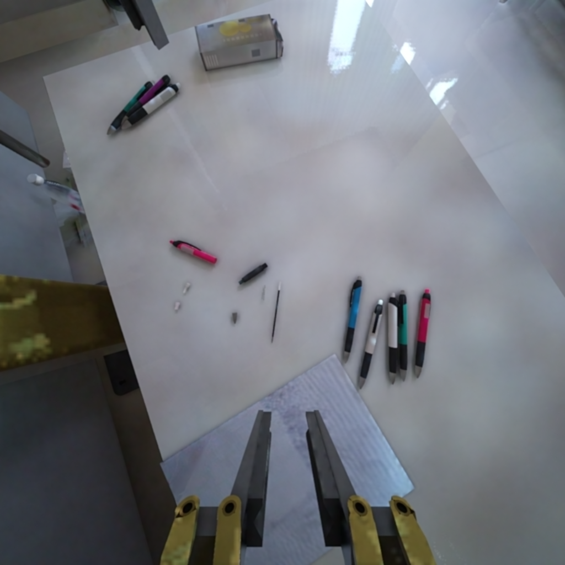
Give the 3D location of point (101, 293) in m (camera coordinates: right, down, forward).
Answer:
(-0.448, 0.028, 0.416)

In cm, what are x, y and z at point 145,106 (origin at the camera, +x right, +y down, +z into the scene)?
(-25.3, -32.5, 31.0)

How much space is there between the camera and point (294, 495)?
23.6 centimetres

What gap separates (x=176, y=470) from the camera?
23.9cm

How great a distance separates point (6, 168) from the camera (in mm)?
518

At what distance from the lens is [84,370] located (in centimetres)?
49.4

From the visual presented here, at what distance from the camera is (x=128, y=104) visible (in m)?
0.311

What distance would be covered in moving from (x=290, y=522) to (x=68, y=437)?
0.566m

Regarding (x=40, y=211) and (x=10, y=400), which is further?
(x=40, y=211)

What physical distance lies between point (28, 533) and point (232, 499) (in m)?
0.634

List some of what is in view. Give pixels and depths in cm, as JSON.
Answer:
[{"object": "white pen", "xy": [364, 362], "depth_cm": 25.4}, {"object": "purple pen", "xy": [138, 105], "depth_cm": 31.2}, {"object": "pink-red pen", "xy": [418, 362], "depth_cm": 25.4}]

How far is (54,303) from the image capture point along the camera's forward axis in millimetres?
322

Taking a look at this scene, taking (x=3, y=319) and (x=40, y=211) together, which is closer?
(x=3, y=319)

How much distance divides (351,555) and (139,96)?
59.6cm

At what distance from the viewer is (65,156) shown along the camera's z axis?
0.631 meters

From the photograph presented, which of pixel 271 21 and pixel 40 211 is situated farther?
pixel 40 211

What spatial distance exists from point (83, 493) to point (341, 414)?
0.651 meters

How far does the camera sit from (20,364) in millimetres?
260
